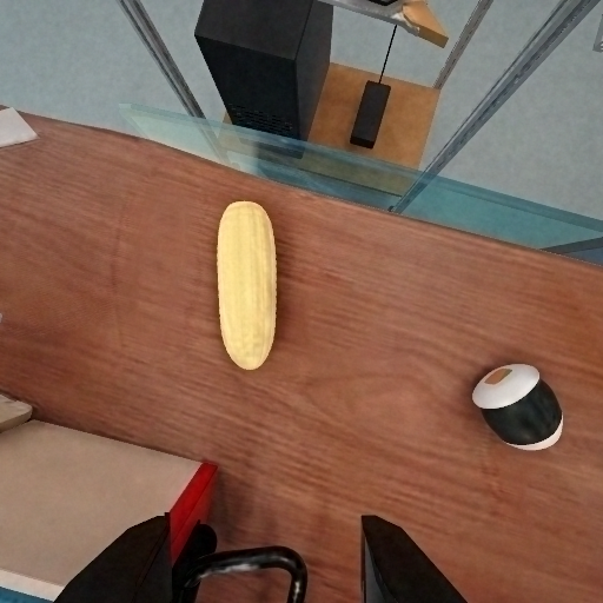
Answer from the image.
Query: How far are the pincers' tips from the yellow corn?
A. 16.6 cm
B. 10.4 cm
Result: B
Query: How far off is the spot at pixel (223, 171) from the hand's fingertips?
A. 29.4 cm
B. 19.0 cm
Result: B
Query: What is the lateral distance, with direction, from the gripper tips to the spot at pixel (369, 306)?
A. 5.1 cm to the right
B. 5.1 cm to the left
Result: A
Query: How much farther forward along the gripper's pointing direction is the spot at pixel (44, 257) than the fingertips?
A. 2.2 cm
B. 9.1 cm
C. 1.1 cm
D. 4.4 cm
Result: B
Query: Up or down, and how much, to bring the fingers in line with the spot at pixel (369, 306) in the wrist camera picture?
A. 8.2 cm down
B. 8.2 cm up
Result: B
